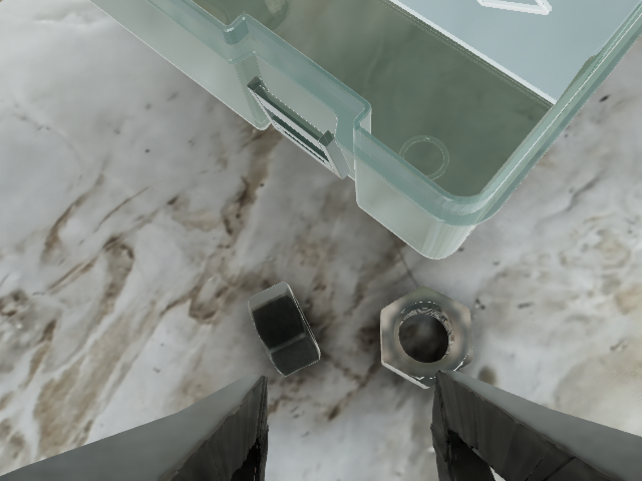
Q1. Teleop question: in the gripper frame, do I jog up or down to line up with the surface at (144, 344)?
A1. down

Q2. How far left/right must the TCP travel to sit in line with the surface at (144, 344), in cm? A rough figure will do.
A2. 6 to the left

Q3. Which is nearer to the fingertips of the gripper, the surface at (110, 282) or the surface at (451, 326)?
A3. surface at (451, 326)

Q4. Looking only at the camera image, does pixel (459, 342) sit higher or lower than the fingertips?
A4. Higher

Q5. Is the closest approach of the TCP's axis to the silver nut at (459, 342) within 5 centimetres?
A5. Yes

